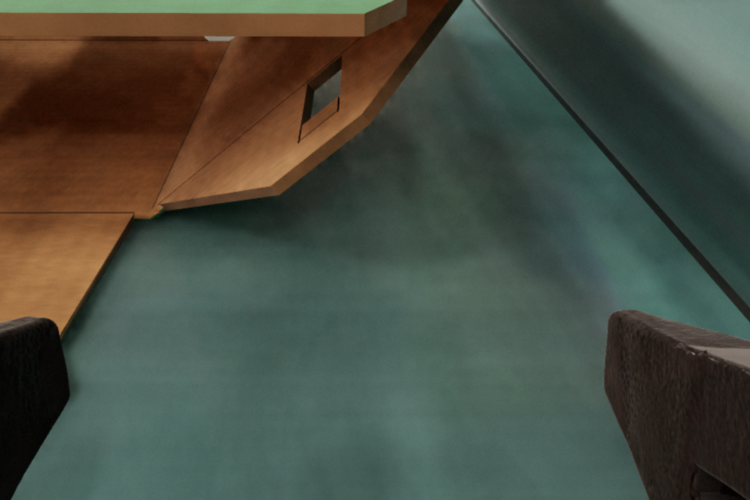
[request] In this picture, the spot at (24, 108) is left of the gripper or right?
[reply] Left, that's it.
[request] In this picture, the spot at (106, 167) is left of the gripper or right?
[reply] Left, that's it.
[request] In this picture, the spot at (76, 315) is left of the gripper or right?
[reply] Left, that's it.
[request] Give me the range from the camera to the spot at (24, 108). Use mm.
[reply] Its depth is about 296 mm.
[request] Looking at this photo, what's the depth of the spot at (76, 315) (mm)?
[reply] It's 189 mm away.
